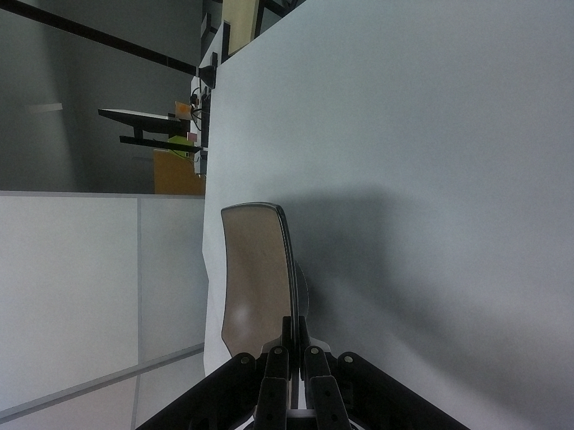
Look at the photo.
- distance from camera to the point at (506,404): 9.4 cm
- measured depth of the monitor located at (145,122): 90.2 cm
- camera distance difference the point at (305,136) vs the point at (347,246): 5.2 cm
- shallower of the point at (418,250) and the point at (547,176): the point at (547,176)
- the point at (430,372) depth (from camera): 12.1 cm
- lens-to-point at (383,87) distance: 14.4 cm
